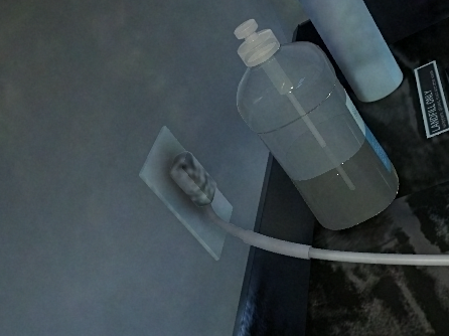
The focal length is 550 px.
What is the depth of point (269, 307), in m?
0.519
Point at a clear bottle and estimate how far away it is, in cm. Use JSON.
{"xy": [279, 88], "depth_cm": 56.0}
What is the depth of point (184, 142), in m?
0.538
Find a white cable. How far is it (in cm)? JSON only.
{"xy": [200, 186], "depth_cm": 48.9}
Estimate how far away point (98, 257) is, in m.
0.385
